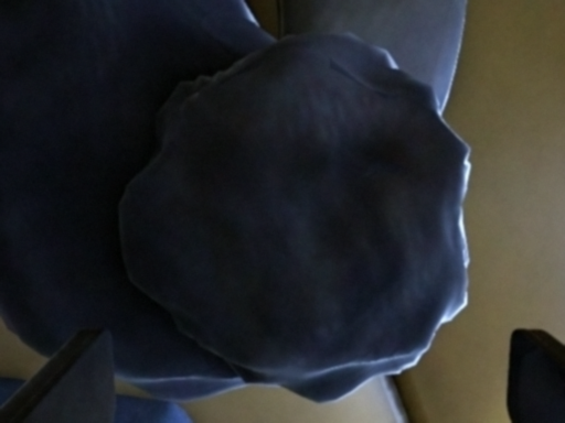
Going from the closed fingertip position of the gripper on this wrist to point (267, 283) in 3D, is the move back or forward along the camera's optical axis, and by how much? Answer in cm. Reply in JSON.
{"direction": "forward", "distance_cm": 4.1}

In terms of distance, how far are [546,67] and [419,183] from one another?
0.823ft

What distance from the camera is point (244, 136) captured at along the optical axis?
15.3 centimetres

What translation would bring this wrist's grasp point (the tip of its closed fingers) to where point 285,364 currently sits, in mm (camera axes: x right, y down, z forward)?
(-5, 22, 51)

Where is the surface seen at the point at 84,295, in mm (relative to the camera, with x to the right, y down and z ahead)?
(-81, 34, 184)

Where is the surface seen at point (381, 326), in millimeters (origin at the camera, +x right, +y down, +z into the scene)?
(37, 43, 167)

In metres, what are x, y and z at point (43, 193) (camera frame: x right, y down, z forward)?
(-0.098, -0.007, 0.185)

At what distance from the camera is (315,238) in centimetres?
15.6

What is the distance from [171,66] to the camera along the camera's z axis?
0.196 metres

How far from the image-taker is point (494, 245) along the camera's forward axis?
13.14 inches

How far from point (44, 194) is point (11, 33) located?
6.5cm

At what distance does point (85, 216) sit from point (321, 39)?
11.9 cm

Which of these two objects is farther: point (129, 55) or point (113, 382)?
point (129, 55)

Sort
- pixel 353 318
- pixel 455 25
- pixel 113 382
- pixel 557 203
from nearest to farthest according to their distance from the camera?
pixel 113 382, pixel 353 318, pixel 455 25, pixel 557 203

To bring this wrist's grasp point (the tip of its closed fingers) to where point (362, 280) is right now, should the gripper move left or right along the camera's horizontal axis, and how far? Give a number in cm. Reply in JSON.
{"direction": "right", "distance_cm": 2.1}

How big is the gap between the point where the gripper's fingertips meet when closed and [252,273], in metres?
0.046

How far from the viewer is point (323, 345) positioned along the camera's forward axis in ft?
0.517

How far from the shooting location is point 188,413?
1.094 feet

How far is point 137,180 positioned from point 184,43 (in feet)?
0.227

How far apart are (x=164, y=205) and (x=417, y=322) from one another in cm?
10.4

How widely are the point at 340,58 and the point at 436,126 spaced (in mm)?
44

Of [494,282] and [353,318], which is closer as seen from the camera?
[353,318]

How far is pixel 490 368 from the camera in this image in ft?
1.130

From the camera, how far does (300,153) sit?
0.154 m

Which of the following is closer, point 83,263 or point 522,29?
point 83,263

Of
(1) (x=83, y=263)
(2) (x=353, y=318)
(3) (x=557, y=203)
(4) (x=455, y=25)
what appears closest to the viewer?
(2) (x=353, y=318)

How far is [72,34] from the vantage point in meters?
0.180
